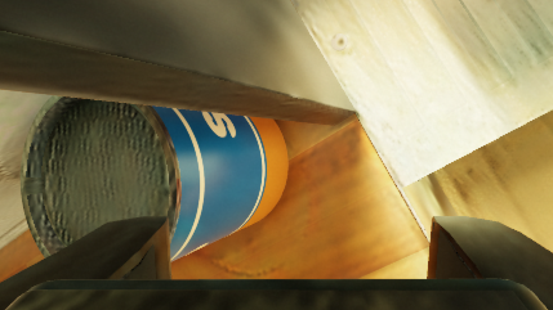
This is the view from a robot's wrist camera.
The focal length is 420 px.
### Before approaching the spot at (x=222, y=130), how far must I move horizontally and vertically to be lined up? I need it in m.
left 0.028 / up 0.012

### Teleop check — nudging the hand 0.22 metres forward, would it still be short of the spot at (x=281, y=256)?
No.

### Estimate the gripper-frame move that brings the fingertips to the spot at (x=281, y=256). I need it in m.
left 0.009 / down 0.056 / forward 0.093

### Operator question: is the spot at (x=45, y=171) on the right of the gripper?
No.

